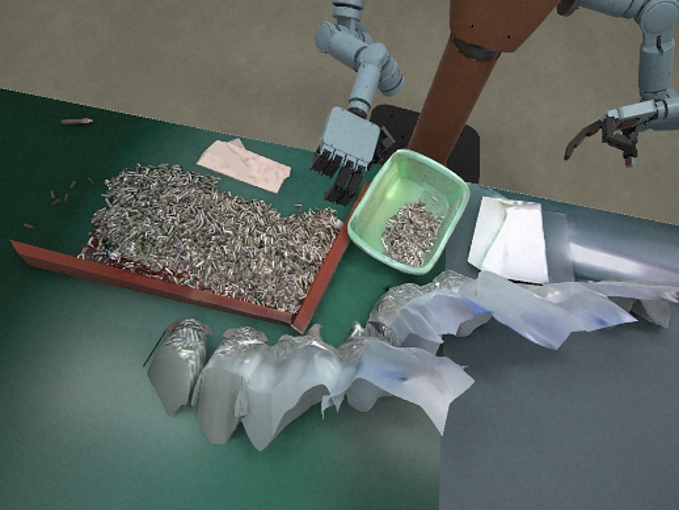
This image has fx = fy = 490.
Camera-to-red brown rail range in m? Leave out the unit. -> 0.954
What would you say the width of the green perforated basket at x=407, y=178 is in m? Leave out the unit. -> 0.223
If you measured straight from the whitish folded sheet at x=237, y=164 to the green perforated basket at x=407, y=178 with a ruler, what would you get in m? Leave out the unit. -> 0.417
